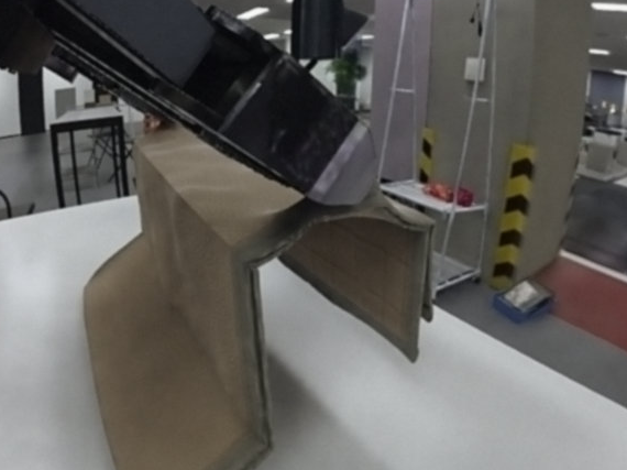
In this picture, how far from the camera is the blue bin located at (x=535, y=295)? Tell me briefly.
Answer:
Around 173.2 centimeters.
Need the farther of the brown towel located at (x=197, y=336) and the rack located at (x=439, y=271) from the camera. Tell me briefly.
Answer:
The rack lies farther out.
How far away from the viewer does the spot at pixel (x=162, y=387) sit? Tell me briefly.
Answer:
Roughly 24.1 centimeters.
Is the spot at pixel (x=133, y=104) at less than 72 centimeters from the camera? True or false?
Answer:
True.
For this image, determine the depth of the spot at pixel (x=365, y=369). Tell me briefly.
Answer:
Somewhere near 32.3 centimeters.
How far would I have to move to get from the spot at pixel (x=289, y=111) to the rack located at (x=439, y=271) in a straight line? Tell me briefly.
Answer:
I get 185.7 centimeters.
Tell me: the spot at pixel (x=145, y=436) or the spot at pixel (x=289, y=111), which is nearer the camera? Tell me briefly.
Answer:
That would be the spot at pixel (x=289, y=111).
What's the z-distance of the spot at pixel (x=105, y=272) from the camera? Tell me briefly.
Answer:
Around 41.8 centimeters.
